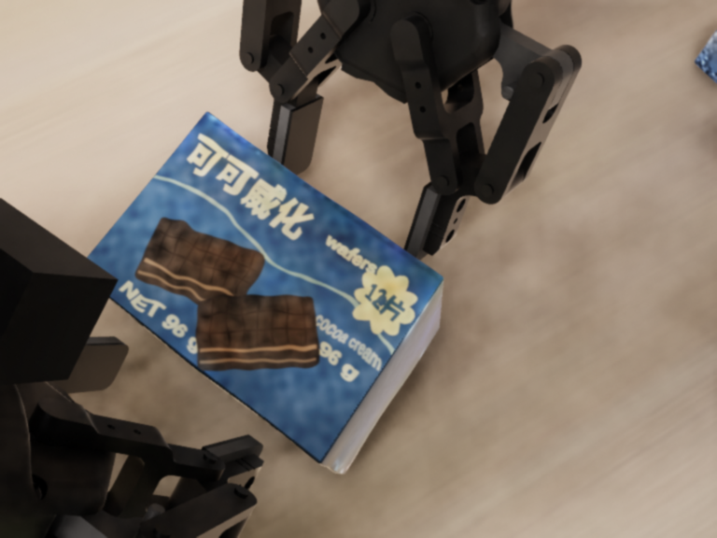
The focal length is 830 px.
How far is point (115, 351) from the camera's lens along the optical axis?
0.337 metres

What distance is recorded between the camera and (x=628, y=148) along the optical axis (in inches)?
16.31

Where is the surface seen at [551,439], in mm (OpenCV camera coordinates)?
(84, 74, 359)

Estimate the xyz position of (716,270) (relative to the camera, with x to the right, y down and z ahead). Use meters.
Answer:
(0.170, 0.001, 0.391)

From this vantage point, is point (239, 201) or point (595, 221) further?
point (595, 221)

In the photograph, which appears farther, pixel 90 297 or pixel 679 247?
pixel 679 247

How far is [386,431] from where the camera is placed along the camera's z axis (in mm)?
358

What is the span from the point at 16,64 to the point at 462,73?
0.248 m

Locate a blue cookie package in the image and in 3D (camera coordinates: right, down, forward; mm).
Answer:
(253, 291), at (-41, 9, 319)

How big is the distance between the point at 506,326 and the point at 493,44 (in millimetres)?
139

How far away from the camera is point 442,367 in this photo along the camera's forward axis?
36.9 cm

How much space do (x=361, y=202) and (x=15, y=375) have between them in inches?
9.87

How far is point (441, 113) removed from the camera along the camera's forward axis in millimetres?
304

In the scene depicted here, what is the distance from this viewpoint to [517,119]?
0.290 meters

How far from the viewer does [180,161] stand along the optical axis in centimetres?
34.0

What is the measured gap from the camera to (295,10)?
35.1 centimetres

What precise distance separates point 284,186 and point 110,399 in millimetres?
121

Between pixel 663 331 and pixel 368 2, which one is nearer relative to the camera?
pixel 368 2
